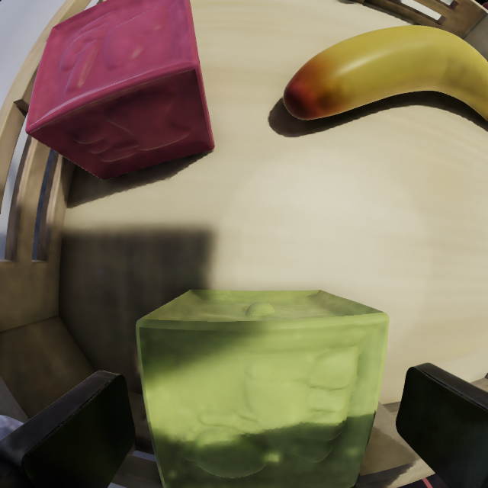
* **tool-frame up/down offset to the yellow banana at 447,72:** up 13 cm
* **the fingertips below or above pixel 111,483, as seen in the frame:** above
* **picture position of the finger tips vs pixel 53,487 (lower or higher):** higher
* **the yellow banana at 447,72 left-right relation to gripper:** right
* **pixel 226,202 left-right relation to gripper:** left
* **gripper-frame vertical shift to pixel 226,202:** up 6 cm
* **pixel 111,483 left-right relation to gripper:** left
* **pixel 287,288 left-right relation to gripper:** right
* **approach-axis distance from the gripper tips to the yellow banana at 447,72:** 1 cm
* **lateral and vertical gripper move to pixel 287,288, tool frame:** right 1 cm; up 3 cm
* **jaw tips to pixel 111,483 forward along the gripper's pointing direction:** 4 cm
